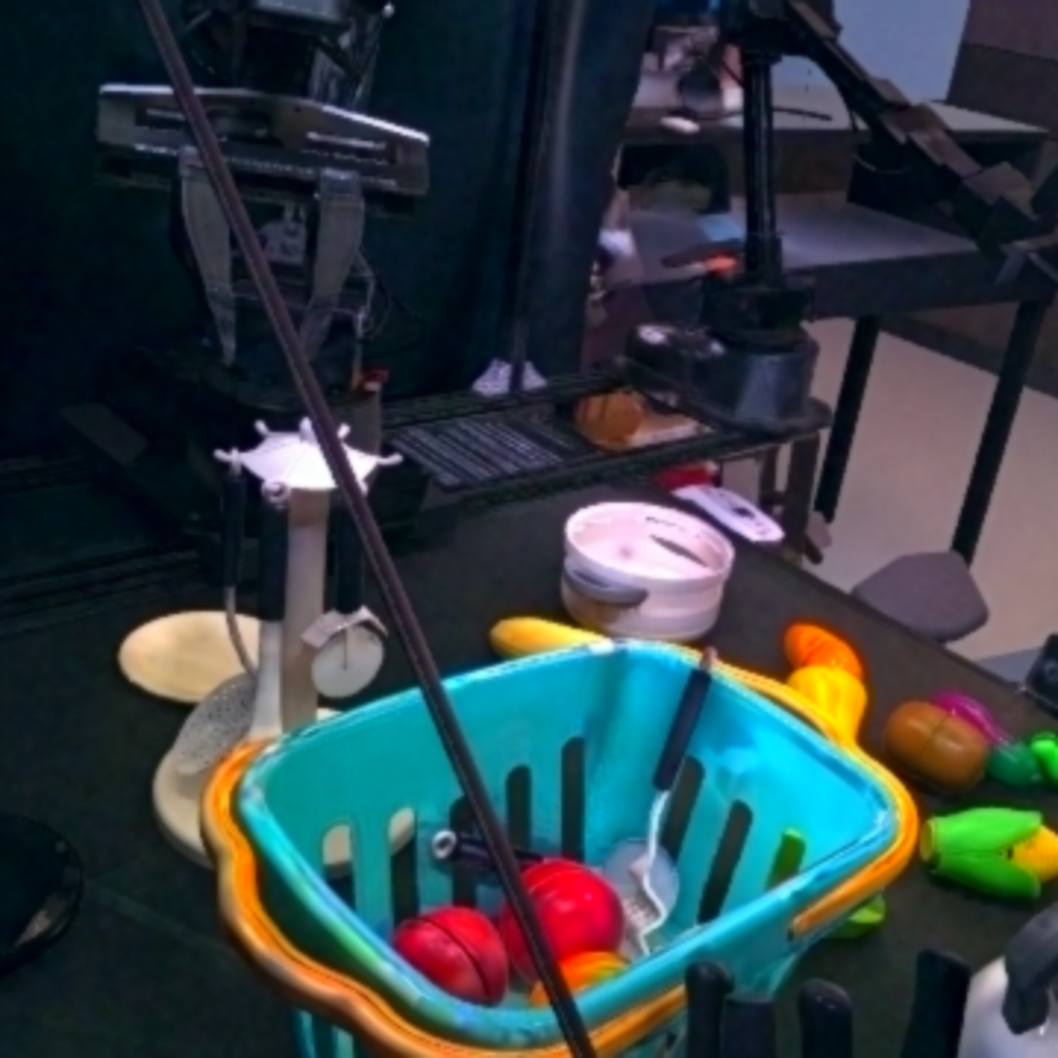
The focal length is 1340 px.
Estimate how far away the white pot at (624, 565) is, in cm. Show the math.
True size ≈ 10.8 cm
Opposite edges: (564, 565), (725, 580)
Apparent size = sqrt((725 - 564)^2 + (580 - 565)^2) = 162 px
Depth = focal length * true size / apparent size = 1340 * 10.8 / 162 = 89.3 cm
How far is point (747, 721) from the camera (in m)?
0.610
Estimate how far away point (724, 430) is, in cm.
125.2
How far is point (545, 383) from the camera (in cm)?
128.7
